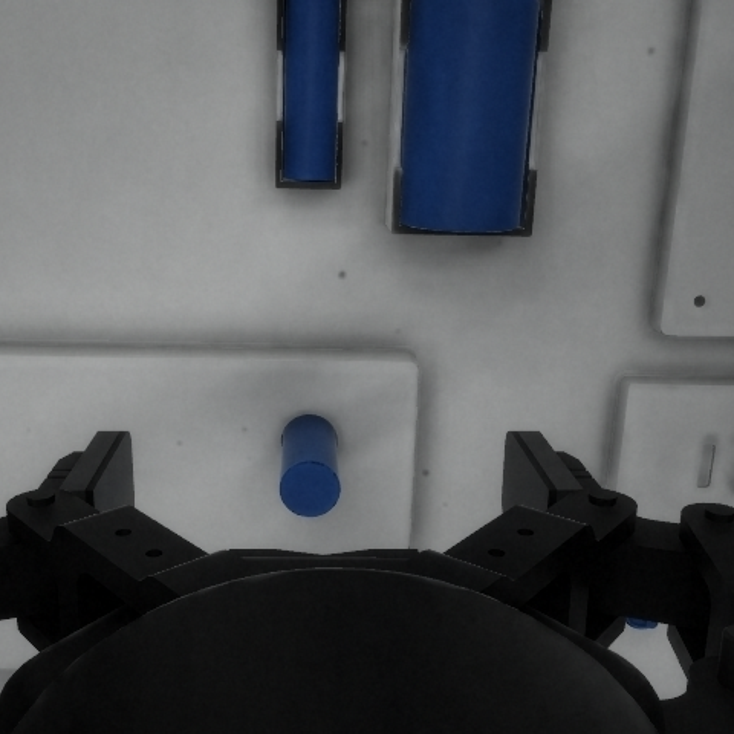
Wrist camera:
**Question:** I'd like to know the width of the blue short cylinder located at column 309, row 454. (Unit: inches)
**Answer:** 0.6 in

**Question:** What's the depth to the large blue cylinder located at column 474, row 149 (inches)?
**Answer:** 9.0 in

